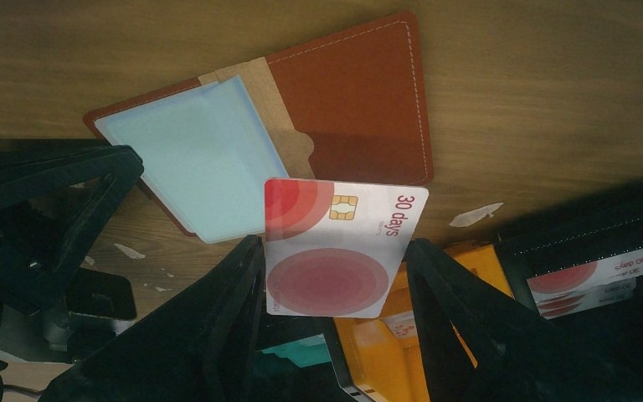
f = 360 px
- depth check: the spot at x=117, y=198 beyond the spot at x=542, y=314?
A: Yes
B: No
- B
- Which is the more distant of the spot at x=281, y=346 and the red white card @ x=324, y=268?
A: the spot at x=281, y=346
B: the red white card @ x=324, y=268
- A
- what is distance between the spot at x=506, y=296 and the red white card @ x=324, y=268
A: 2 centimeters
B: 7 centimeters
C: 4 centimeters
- B
